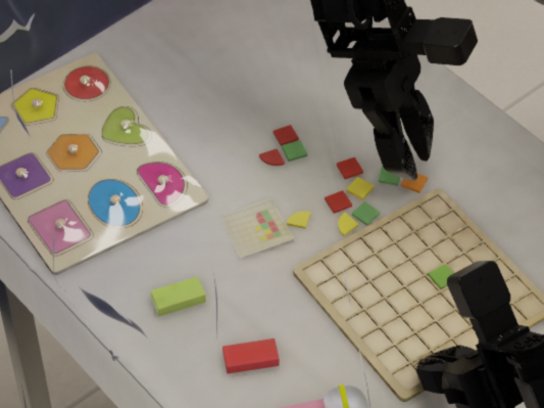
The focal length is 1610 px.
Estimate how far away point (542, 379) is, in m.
1.517
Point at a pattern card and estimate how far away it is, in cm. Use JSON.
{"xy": [259, 217], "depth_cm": 193.4}
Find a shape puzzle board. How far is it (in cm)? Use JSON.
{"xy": [83, 146], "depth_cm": 199.5}
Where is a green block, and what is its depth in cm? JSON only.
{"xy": [179, 290], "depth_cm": 185.1}
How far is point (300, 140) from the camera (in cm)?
200.6
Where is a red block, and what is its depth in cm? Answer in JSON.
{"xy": [243, 361], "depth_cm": 178.9}
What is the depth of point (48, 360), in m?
2.701
